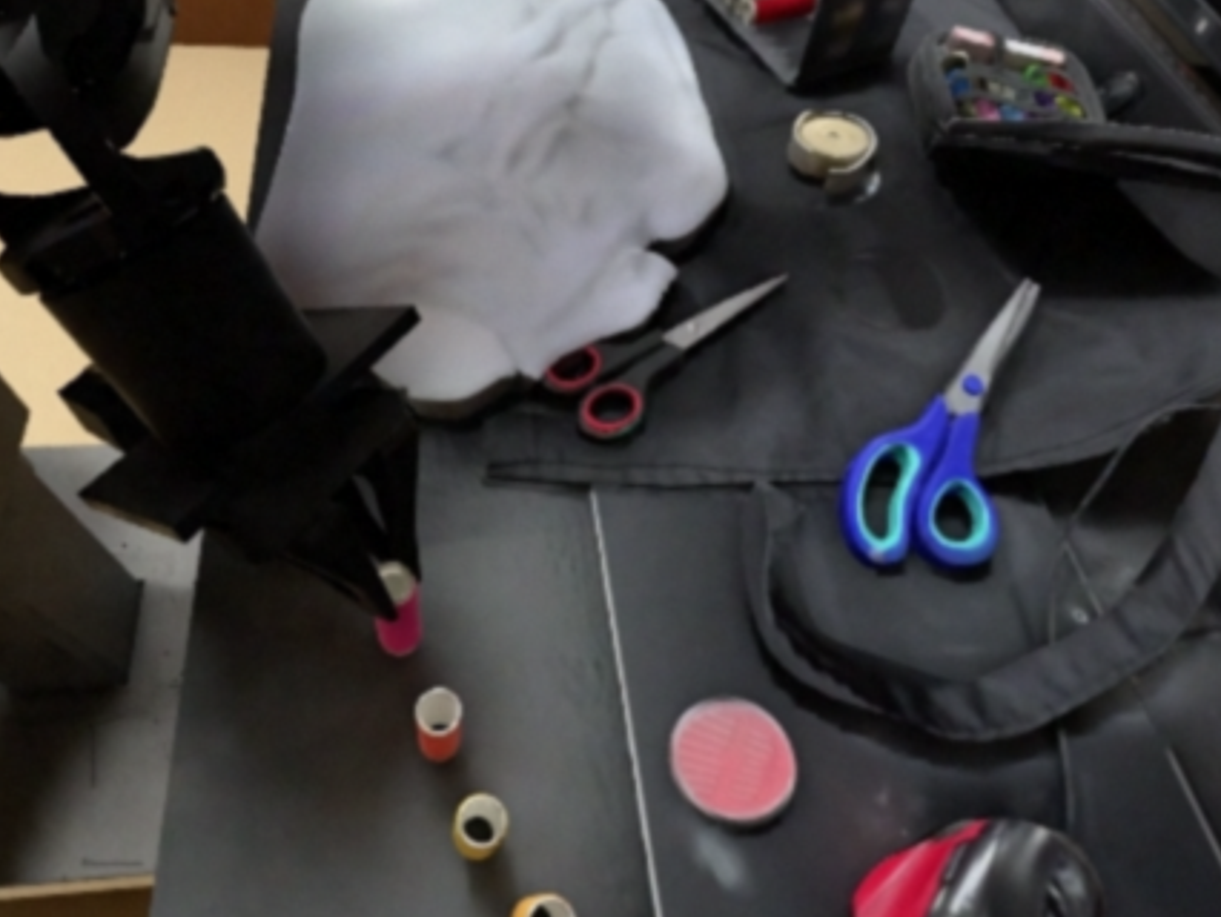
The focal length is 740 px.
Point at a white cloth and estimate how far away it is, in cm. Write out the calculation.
Position in the image: (517, 245)
Edges: (278, 165), (710, 219)
Span in the image = sqrt((710 - 278)^2 + (219 - 165)^2) = 435 px
Real span: about 27.7 cm
Distance = focal length * real span / span in the image = 740 * 27.7 / 435 = 47.1 cm
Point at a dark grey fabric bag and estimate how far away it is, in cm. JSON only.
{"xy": [910, 233], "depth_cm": 46.8}
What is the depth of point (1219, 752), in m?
0.354
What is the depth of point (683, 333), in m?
0.434
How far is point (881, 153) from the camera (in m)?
0.504
